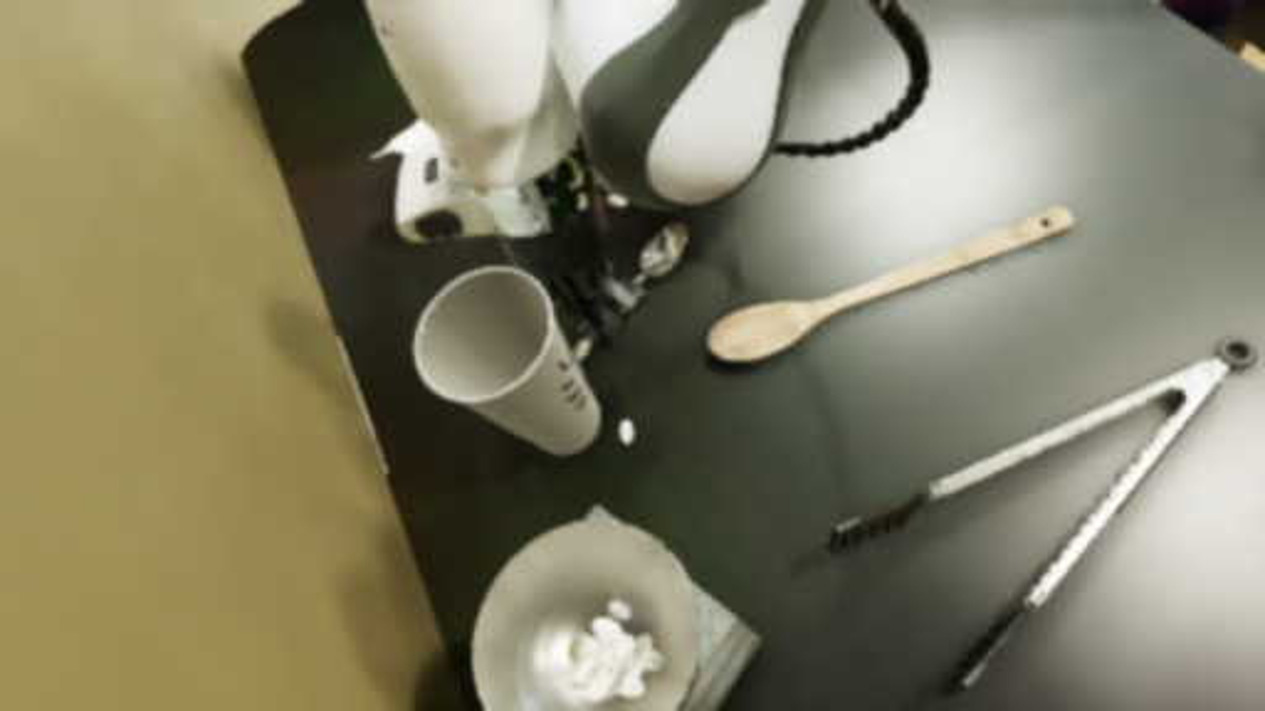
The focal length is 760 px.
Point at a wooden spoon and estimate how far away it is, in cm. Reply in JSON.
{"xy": [772, 336], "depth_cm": 62.3}
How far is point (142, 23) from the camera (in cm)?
72.8
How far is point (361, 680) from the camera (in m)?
0.459
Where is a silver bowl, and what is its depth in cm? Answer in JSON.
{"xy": [579, 564], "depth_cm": 44.4}
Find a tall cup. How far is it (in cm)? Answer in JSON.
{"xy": [510, 351], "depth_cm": 59.3}
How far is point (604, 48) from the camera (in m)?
0.344
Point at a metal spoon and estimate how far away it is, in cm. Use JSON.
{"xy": [668, 238], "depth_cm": 69.1}
